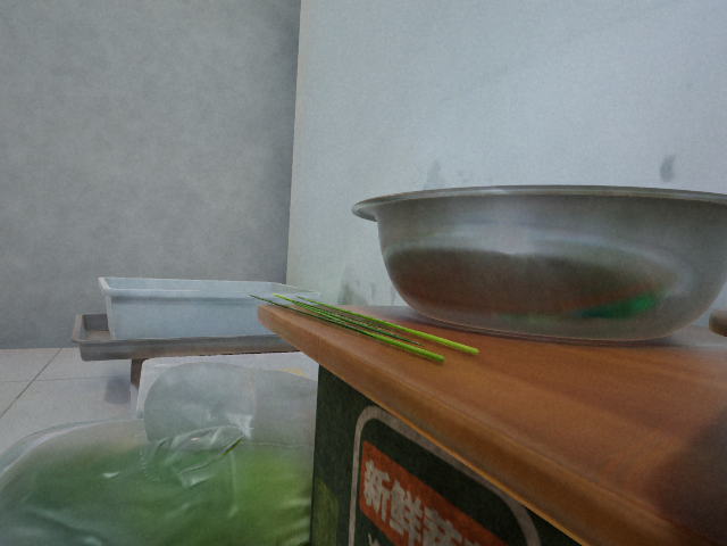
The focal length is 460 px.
Q: I want the depth gap: how far behind the single green chive stalk near (386, 339) is the shallow rectangular tray near (98, 348)?
A: 0.641 metres
Q: In terms of distance from the camera, does the steel bowl near (431, 254) exceed the spot at pixel (235, 455)?
A: no
Q: Depth-wise, which is further back, the spot at pixel (399, 284) or the spot at pixel (201, 427)?
A: the spot at pixel (201, 427)
Q: Please verify whether the lens is less than 0.2 metres from the spot at pixel (667, 276).
A: no
Q: distance from camera to the spot at pixel (199, 516)?
A: 0.464 metres
Q: What's the z-distance of the spot at pixel (391, 246) from the camera?
A: 0.379 metres
